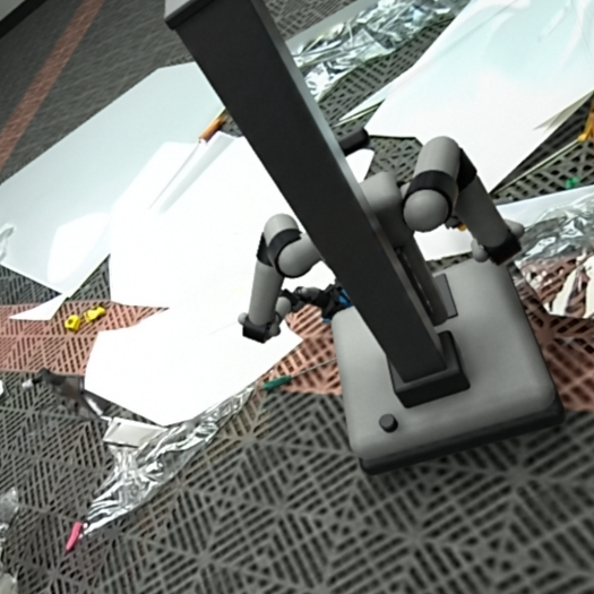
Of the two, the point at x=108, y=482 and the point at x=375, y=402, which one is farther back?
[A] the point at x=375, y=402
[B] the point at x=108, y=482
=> B
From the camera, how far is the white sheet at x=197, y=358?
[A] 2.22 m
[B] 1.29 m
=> A
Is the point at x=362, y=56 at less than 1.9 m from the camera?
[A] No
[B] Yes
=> A
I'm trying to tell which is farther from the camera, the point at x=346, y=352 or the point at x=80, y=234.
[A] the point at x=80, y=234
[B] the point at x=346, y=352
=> A
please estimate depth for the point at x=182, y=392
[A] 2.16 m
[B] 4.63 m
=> A
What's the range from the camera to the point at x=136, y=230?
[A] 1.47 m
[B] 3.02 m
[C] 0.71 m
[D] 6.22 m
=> B
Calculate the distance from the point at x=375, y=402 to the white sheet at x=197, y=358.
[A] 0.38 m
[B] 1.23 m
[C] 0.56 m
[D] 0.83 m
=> D
